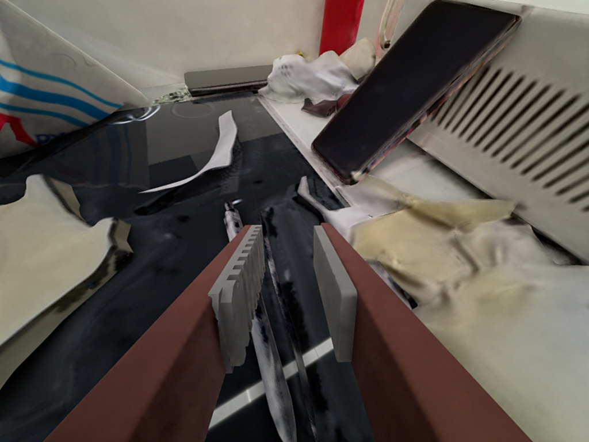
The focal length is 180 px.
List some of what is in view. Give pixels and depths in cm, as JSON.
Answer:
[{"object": "slim pointed pen", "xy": [280, 399], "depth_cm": 7.9}, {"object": "flat black phone", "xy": [223, 84], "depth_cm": 27.1}, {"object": "pale irregular scrap", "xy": [341, 221], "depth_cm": 14.5}, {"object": "crumpled white scrap", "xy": [285, 79], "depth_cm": 26.8}, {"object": "leaning black phone", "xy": [429, 46], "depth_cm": 15.1}, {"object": "dark maroon scrap", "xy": [319, 110], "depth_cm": 26.2}]

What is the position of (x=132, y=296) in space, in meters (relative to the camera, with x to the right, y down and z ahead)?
(-0.099, 0.046, 0.112)

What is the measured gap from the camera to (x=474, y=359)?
83mm

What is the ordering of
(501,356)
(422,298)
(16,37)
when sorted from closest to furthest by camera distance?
(501,356) → (422,298) → (16,37)

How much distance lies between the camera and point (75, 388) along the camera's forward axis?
0.09 metres

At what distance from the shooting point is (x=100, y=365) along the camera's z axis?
9.3cm

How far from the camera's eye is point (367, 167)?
0.550 ft

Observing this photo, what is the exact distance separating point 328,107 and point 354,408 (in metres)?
0.31

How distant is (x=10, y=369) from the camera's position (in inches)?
3.26

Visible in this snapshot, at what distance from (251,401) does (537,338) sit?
0.14 metres

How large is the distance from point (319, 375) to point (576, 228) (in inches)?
8.07

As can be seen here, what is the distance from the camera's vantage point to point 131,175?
0.561 feet

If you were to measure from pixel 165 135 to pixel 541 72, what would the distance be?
323 mm

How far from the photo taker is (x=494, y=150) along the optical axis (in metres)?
0.15

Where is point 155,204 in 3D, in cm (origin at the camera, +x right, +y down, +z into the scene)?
(-11.6, -1.4, 15.3)

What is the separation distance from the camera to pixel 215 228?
14.1 cm

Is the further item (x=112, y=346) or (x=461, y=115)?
(x=461, y=115)

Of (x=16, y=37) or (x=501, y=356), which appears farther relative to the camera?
(x=16, y=37)
